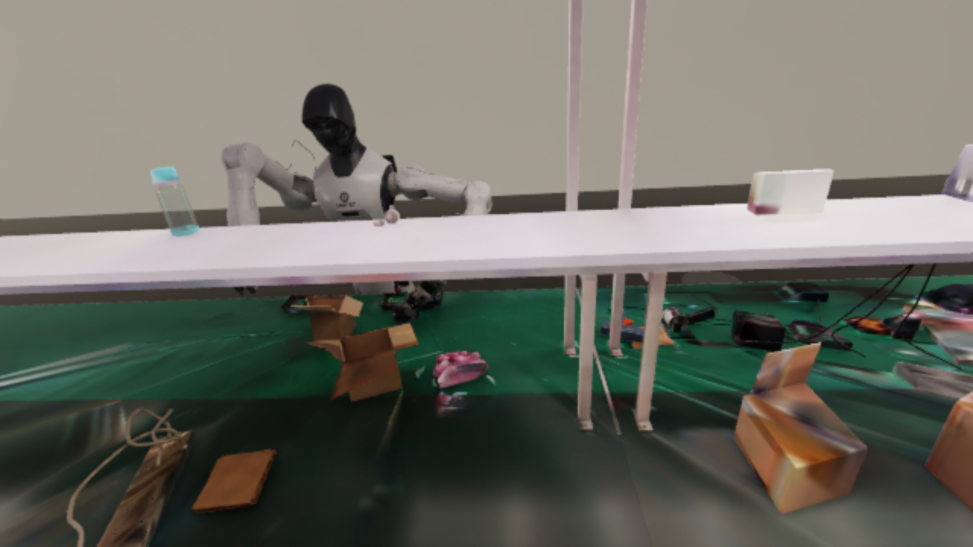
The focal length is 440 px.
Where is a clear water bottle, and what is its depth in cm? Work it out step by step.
Position in the image: (172, 193)
Opposite edges: (161, 167), (186, 235)
Apparent span = √((186 - 161)² + (235 - 167)²) = 72 px
Real span ≈ 18.9 cm
Depth = focal length × real span / apparent span = 440 × 18.9 / 72 = 115.5 cm
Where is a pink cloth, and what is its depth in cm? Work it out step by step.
Position in the image: (459, 369)
Opposite edges: (433, 373), (483, 360)
Apparent span = √((483 - 433)² + (373 - 360)²) = 52 px
Real span ≈ 15.8 cm
Depth = focal length × real span / apparent span = 440 × 15.8 / 52 = 133.7 cm
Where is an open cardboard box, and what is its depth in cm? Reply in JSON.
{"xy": [327, 310], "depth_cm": 145.6}
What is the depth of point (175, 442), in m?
1.129
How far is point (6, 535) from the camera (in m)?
0.949
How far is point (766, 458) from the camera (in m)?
0.923
